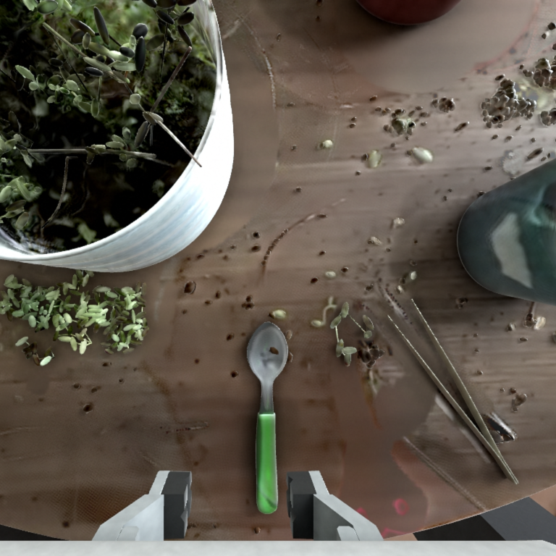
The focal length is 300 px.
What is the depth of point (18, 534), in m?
0.288
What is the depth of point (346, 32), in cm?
22.5
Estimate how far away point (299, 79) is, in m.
0.225
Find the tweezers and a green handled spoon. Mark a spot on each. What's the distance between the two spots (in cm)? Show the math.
Tweezers: pixel (453, 373), depth ≈ 21.6 cm
Green handled spoon: pixel (262, 362), depth ≈ 22.1 cm
Difference across the image ≈ 13.8 cm
Depth difference = 22.1 - 21.6 = 0.5 cm
Distance = sqrt(difference across the image^2 + depth difference^2) = sqrt(13.8^2 + 0.5^2) = 13.8 cm
